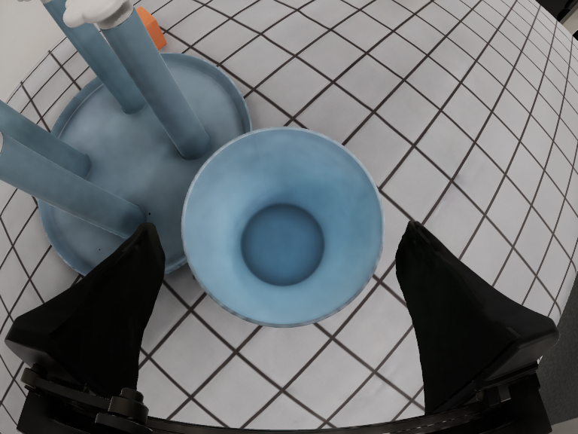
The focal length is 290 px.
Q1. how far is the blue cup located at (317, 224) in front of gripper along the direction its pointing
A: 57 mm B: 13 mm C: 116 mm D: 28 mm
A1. A

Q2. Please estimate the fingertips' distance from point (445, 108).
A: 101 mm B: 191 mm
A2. B

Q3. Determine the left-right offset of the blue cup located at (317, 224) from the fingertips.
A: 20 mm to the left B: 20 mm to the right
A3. B

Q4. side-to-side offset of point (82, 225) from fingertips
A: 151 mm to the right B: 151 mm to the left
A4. B

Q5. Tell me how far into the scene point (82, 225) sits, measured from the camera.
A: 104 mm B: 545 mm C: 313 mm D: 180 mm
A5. D

